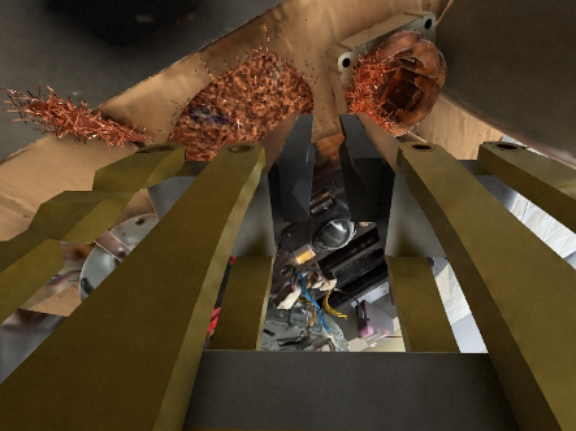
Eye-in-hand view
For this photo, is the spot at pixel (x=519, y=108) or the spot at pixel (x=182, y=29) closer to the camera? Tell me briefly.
The spot at pixel (x=519, y=108), it seems.
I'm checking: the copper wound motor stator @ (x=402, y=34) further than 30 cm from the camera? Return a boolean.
False
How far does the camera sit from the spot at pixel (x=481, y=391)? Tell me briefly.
Around 1.8 cm.
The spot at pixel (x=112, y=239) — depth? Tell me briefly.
It's about 17.7 cm away.
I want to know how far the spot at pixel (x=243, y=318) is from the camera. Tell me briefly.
That's 5.3 cm.
